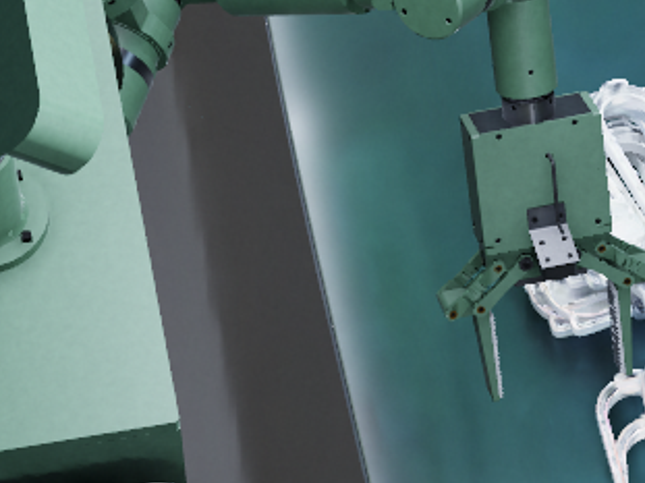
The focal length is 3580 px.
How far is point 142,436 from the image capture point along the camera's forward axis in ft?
6.267

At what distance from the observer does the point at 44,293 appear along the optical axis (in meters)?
1.952

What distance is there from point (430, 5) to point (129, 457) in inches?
21.27

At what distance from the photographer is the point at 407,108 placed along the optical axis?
9.665 ft

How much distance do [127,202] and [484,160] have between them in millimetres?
541

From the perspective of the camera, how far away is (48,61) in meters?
1.811

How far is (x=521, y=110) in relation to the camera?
2.471m

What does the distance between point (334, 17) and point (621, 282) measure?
1.792 feet

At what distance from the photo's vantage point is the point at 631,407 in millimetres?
2781

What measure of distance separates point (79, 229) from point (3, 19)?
0.179 m

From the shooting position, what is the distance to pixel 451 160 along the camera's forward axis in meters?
2.916

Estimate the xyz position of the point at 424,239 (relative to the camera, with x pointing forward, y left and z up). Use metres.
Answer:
(2.873, -0.081, 0.002)

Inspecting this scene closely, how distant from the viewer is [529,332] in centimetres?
282.2

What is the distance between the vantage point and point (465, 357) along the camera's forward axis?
2.810 metres

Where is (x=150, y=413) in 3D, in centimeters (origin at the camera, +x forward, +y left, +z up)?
(190.7, 9.2, -9.2)

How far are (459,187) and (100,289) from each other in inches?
38.53

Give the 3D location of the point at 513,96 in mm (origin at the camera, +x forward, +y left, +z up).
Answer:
(2465, -131, 100)
